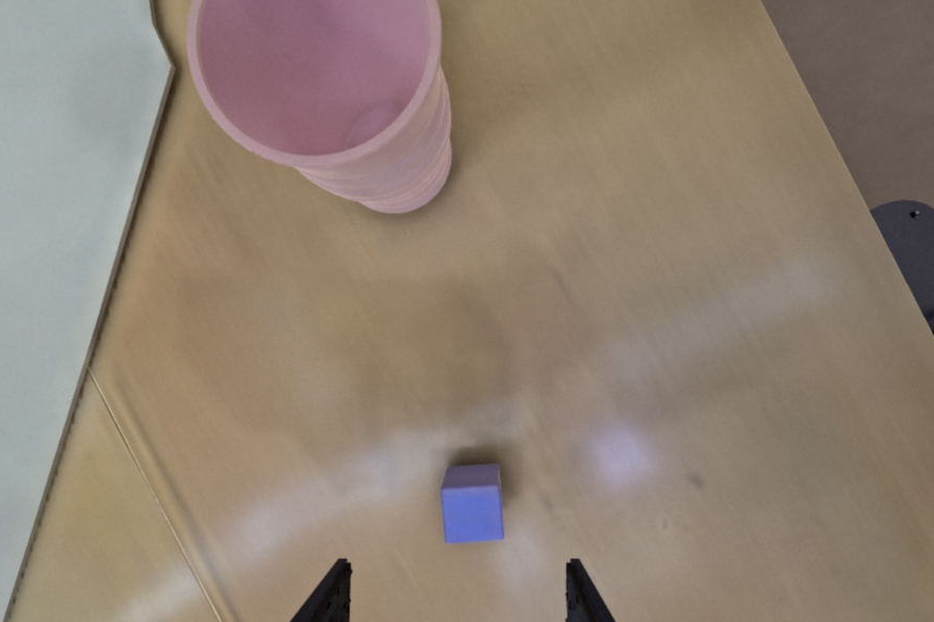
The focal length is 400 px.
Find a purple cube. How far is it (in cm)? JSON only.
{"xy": [474, 511], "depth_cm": 19.8}
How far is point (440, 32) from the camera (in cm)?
12.1
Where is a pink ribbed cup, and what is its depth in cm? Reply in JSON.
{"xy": [317, 60], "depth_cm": 17.4}
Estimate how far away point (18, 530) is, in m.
0.231
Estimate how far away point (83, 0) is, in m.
0.225
